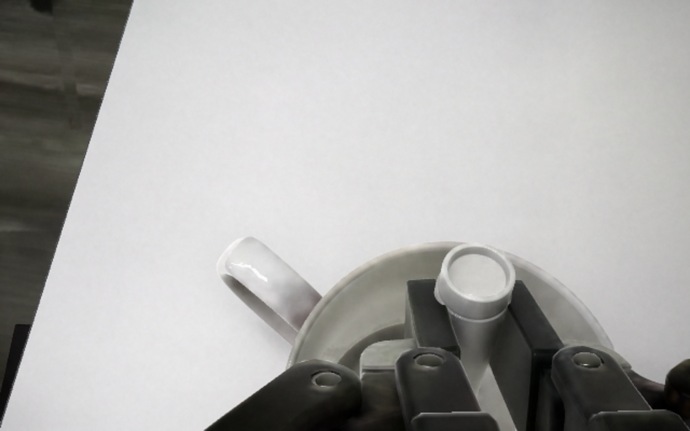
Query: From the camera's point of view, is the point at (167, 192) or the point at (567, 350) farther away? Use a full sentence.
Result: Between the point at (567, 350) and the point at (167, 192), the more distant from the lens is the point at (167, 192).
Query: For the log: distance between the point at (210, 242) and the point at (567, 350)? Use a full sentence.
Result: Going straight from the point at (210, 242) to the point at (567, 350) covers 196 mm.
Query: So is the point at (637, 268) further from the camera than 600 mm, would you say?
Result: No.
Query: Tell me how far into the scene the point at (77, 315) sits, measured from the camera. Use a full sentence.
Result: The point at (77, 315) is at a depth of 286 mm.
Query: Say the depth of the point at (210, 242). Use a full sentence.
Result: In this image, the depth of the point at (210, 242) is roughly 298 mm.
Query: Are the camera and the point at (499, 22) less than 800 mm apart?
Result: Yes.
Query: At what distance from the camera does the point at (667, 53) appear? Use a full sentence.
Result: The photo places the point at (667, 53) at a depth of 333 mm.
